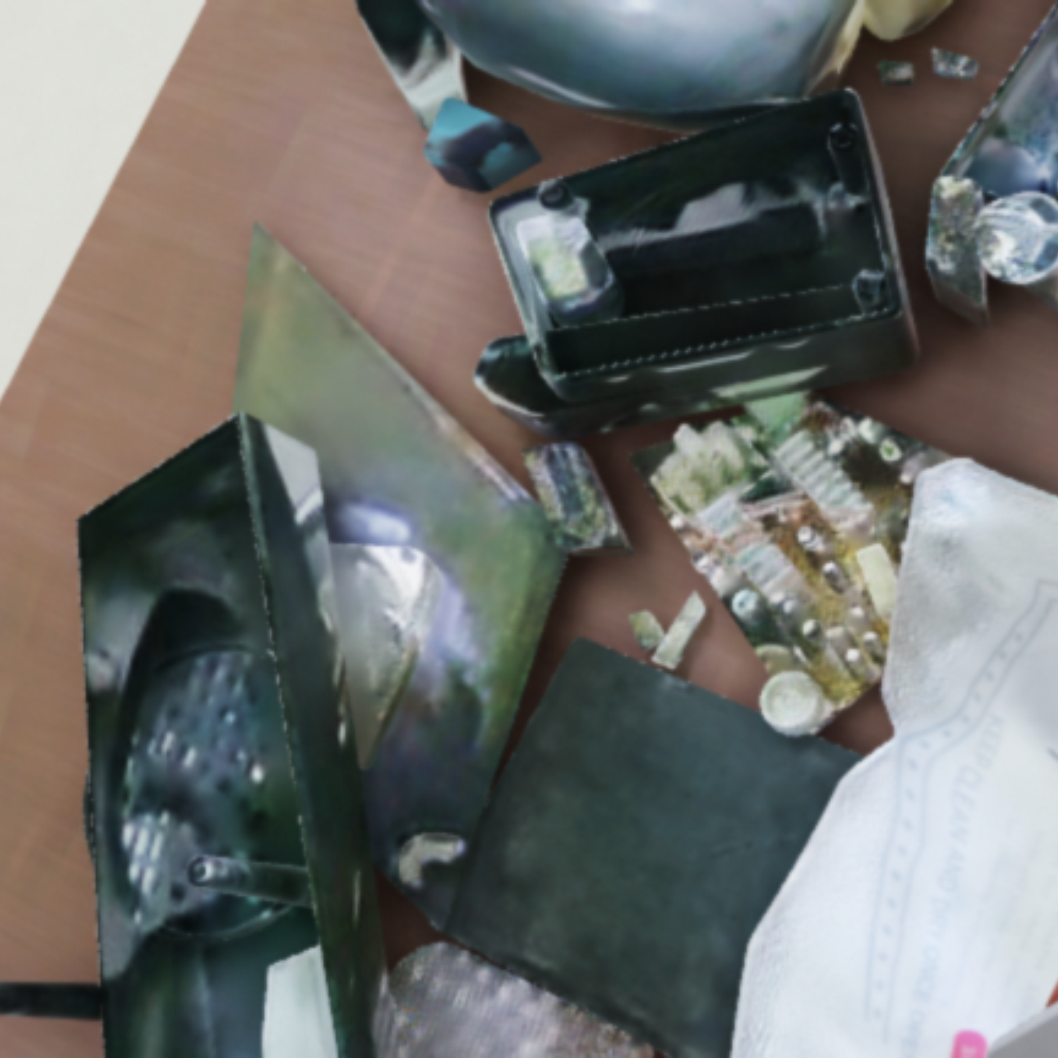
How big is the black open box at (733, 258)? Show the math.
True size ≈ 10.6 cm
Edge pixels: (517, 305), (893, 225)
Apparent size = sqrt((893 - 517)^2 + (305 - 225)^2) = 384 px
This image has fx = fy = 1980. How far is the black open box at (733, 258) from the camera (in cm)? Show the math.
Distance = focal length * true size / apparent size = 1980 * 10.6 / 384 = 54.7 cm
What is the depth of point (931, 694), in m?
0.51
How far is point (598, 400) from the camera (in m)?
0.55
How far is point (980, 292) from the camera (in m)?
0.53
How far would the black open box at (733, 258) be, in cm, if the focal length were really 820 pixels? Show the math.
Distance = focal length * true size / apparent size = 820 * 10.6 / 384 = 22.6 cm
